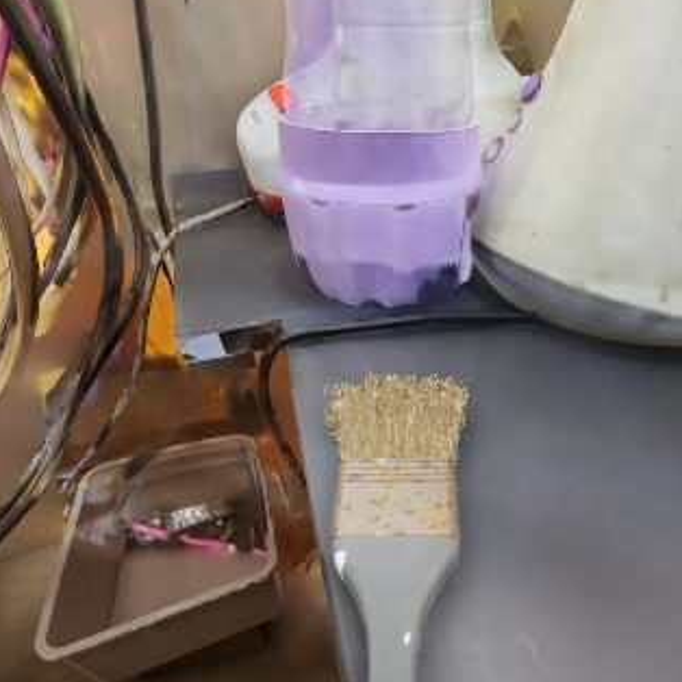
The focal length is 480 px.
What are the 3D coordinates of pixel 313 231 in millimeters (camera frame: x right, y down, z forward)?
(-8, -49, 264)

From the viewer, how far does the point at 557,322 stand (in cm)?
24.3

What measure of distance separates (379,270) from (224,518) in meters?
0.466

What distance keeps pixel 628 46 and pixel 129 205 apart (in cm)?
34.9

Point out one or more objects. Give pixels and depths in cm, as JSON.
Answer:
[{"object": "small purple jar", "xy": [337, 213], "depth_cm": 24.6}, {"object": "dark plastic box", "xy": [116, 583], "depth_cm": 54.4}, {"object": "brown bristle brush", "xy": [389, 552], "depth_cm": 13.2}]

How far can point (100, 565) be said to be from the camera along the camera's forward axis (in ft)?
1.731

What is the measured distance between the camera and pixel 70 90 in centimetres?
36.1

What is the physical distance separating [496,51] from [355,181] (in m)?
0.206

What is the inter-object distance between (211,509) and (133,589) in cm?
11.7

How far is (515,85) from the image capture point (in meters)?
0.354

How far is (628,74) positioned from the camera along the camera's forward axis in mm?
213

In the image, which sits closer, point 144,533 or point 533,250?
point 533,250

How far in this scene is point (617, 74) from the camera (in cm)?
21.7

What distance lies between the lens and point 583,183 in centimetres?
22.1

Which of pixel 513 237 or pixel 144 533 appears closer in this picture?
pixel 513 237

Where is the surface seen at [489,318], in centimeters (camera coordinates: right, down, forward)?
(8.2, -0.8, 24.8)

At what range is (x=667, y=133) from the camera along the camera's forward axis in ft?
0.670
